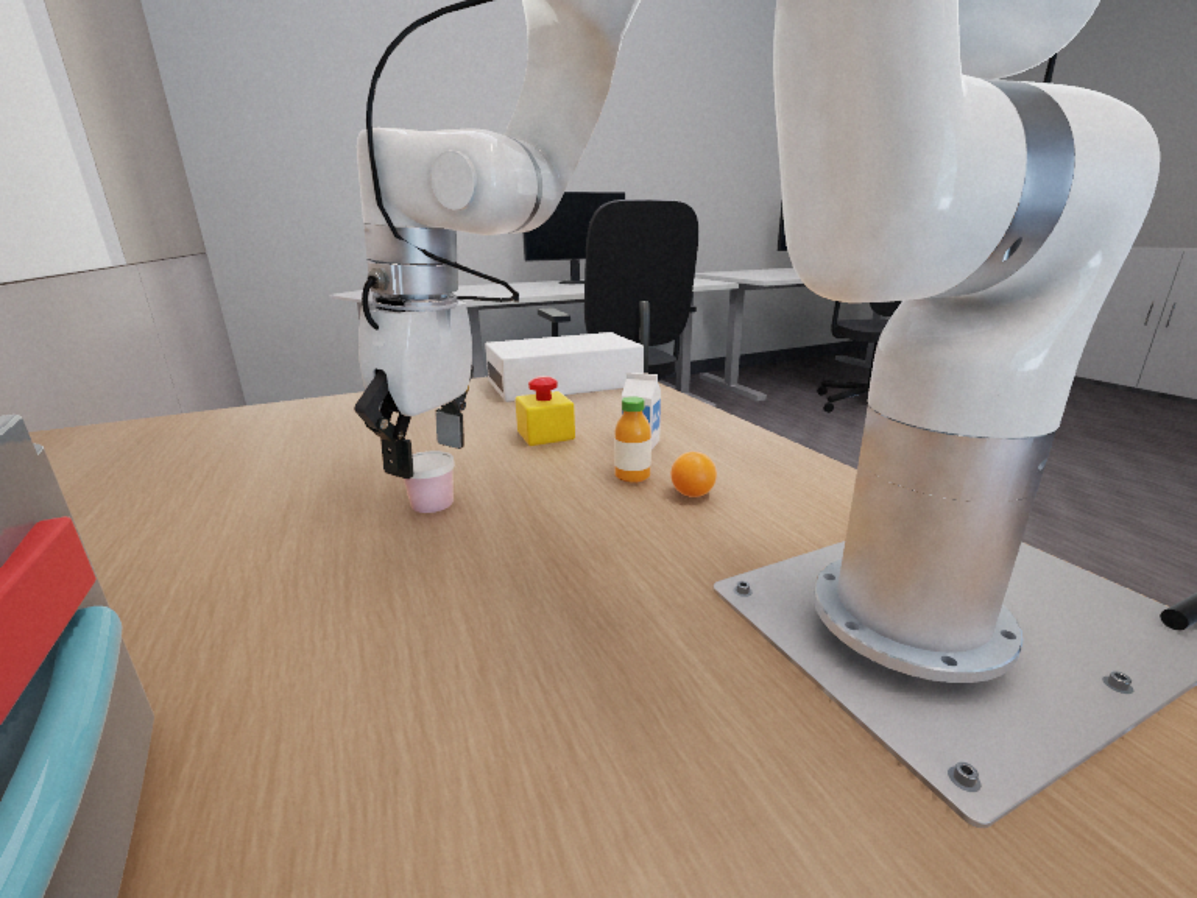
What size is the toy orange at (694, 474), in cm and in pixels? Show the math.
Real span ≈ 4.9 cm
Opposite edges: (670, 474), (716, 474)
Span in pixels = 716 − 670 = 46 px
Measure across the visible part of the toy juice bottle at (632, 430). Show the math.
Real span ≈ 9.8 cm
Opposite edges: (632, 395), (632, 481)
Span in pixels = 481 − 395 = 86 px
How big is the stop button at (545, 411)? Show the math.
Real span ≈ 9.3 cm
Opposite edges: (545, 376), (545, 444)
Span in pixels = 444 − 376 = 68 px
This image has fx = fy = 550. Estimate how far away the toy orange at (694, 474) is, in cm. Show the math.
Depth = focal length × real span ÷ span in pixels = 550 × 4.9 ÷ 46 = 58.6 cm
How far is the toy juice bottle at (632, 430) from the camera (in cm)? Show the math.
Depth = focal length × real span ÷ span in pixels = 550 × 9.8 ÷ 86 = 62.7 cm
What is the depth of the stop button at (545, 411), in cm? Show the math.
Depth = focal length × real span ÷ span in pixels = 550 × 9.3 ÷ 68 = 75.2 cm
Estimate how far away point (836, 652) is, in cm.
37.6
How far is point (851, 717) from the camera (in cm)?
33.0
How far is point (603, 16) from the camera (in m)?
0.376
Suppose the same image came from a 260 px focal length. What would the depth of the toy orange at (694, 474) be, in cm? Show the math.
Depth = focal length × real span ÷ span in pixels = 260 × 4.9 ÷ 46 = 27.7 cm
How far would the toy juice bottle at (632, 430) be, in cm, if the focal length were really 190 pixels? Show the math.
Depth = focal length × real span ÷ span in pixels = 190 × 9.8 ÷ 86 = 21.7 cm
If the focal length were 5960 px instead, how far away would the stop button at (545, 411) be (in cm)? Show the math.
Depth = focal length × real span ÷ span in pixels = 5960 × 9.3 ÷ 68 = 815.1 cm
